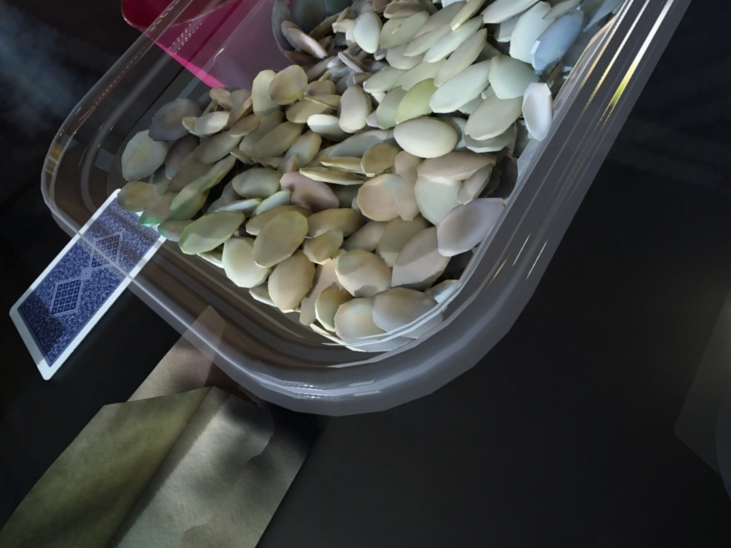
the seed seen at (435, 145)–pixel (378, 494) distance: 9.8 cm
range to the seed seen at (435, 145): 8.2 cm
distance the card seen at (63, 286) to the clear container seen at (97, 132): 11.0 cm
